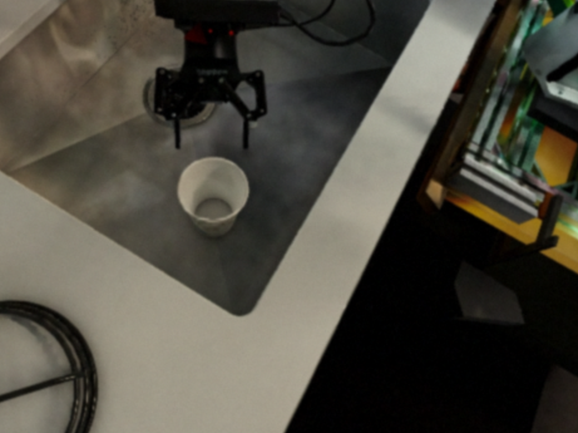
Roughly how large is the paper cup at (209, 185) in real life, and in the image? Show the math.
Real size ≈ 9.3 cm
Edge pixels: (193, 162), (234, 220)
Size in pixels = √((234 − 193)² + (220 − 162)²) = 71 px
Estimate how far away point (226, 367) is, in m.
0.370
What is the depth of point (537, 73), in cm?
65.6
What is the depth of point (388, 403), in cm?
119.3
